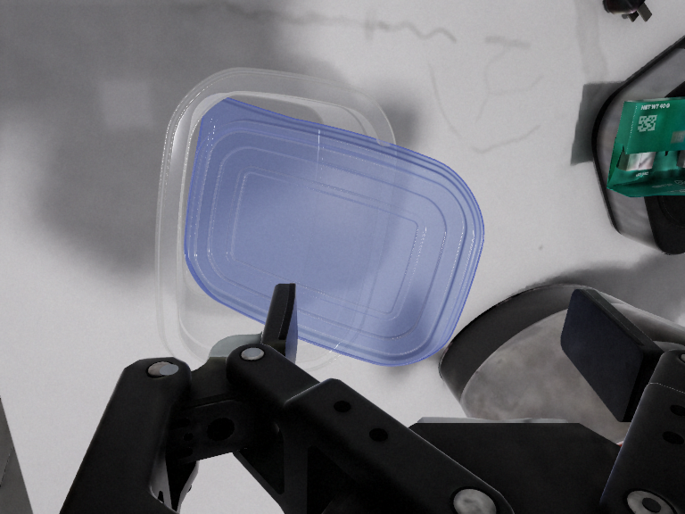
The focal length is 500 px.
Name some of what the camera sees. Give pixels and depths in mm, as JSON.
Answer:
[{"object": "blue lid", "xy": [399, 237], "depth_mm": 254}]

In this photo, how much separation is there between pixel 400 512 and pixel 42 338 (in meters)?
0.283

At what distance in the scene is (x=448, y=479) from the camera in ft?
0.243

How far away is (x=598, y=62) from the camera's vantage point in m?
0.357

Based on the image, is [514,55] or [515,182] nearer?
[514,55]

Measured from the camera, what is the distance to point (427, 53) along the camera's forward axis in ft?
1.009

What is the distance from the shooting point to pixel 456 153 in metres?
0.343

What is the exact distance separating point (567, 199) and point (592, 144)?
0.045 m

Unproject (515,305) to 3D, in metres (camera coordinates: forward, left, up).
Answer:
(0.403, -0.139, -0.039)

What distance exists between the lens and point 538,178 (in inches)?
14.88

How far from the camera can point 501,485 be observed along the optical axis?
0.082 metres

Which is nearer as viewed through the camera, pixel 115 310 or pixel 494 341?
pixel 115 310

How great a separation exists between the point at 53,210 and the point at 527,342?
0.317 metres

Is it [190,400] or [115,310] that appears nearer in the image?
[190,400]

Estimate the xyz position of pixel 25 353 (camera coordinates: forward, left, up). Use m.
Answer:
(0.289, 0.184, -0.056)

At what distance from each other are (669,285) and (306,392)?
516mm

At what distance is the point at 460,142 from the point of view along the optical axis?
34.1cm

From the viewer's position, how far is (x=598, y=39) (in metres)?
0.349
